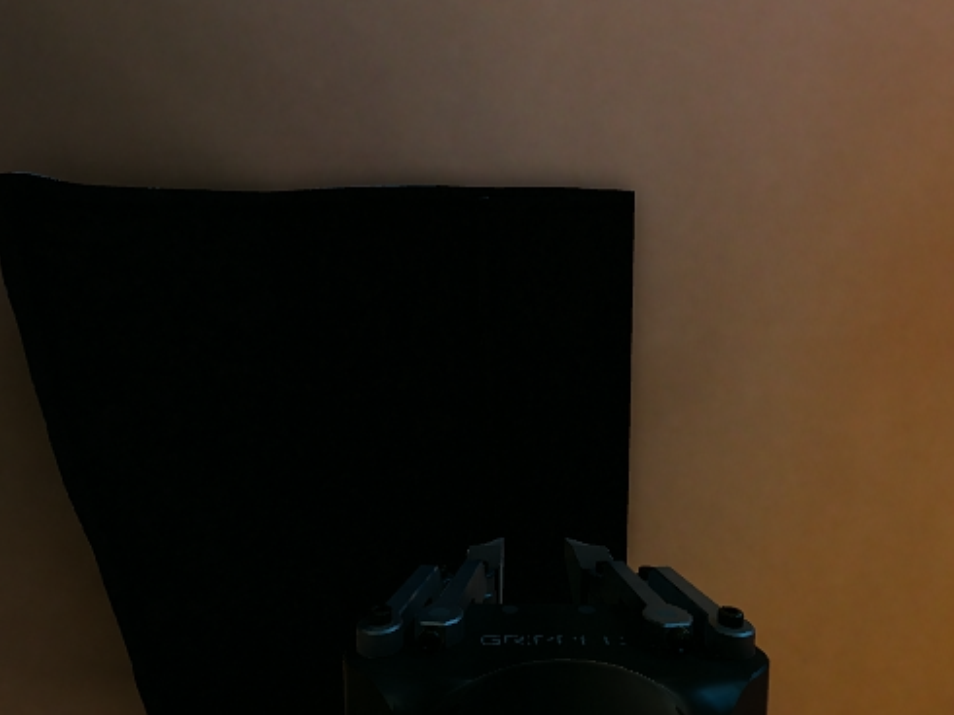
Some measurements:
Prompt: Follow the gripper's pointing line: does it get within 2 cm of point 419,534? Yes or no?
Response: no

Prompt: Work out how far the gripper fingertips are from point 534,534. Measure in centimeters.
Response: 2.9 cm

Prompt: How far away along the pointing direction is point 419,534 from the gripper fingertips? Measure in centimeters.
Response: 1.1 cm

